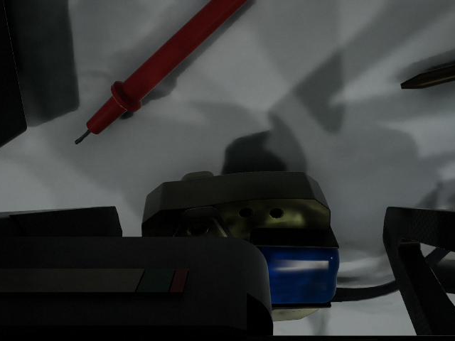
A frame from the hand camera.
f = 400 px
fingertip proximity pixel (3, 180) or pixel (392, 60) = pixel (392, 60)
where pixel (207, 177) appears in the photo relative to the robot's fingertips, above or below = above
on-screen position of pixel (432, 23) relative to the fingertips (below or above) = above
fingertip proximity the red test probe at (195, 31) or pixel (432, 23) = red test probe at (195, 31)
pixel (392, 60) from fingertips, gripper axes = right 52 mm, up 55 mm and forward 25 mm
